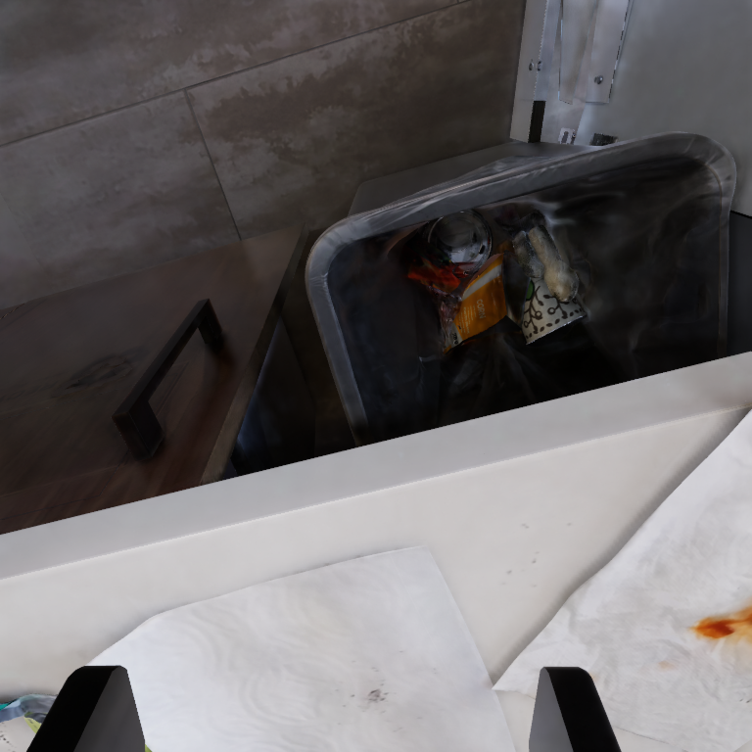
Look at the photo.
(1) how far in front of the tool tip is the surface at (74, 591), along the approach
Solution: 15 centimetres
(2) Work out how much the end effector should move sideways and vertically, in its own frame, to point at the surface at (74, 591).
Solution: left 14 centimetres, then down 12 centimetres
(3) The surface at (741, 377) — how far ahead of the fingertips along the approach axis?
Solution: 17 centimetres
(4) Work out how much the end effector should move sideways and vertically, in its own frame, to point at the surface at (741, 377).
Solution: right 17 centimetres, then down 2 centimetres
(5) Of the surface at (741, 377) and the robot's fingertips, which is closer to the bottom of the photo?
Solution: the robot's fingertips
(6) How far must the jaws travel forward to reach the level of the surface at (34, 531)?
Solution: 18 centimetres
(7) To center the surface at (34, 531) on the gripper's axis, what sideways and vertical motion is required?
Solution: left 17 centimetres, then down 11 centimetres
